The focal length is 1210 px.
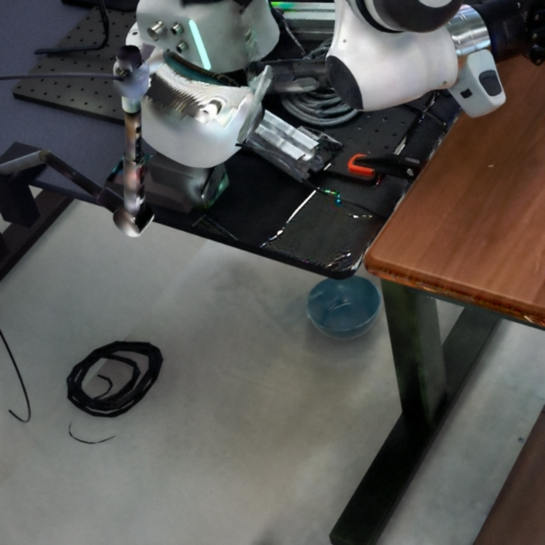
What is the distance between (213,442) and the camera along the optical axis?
7.231 feet

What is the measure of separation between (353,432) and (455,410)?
186mm

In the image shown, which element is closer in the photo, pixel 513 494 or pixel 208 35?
pixel 208 35

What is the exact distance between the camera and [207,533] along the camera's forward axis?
2075 millimetres

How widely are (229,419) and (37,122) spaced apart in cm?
73.5

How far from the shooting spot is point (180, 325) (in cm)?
241.6

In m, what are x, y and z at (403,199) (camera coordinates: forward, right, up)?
(1.440, 0.156, 0.087)

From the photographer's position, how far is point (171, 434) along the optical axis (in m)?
2.234

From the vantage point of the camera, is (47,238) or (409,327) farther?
(47,238)

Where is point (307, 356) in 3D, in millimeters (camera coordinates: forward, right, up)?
(2304, 66, -160)

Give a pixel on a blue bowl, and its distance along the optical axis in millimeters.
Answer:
(330, 309), 2368 millimeters

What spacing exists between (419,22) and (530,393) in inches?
41.36

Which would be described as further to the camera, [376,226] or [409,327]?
[409,327]

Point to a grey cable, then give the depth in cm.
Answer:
(300, 113), 161.0 cm

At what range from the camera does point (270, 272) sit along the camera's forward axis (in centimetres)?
247.3

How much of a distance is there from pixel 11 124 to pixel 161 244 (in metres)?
0.857

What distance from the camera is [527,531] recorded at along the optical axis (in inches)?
74.67

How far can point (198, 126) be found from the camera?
4.730ft

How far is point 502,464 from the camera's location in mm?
2067
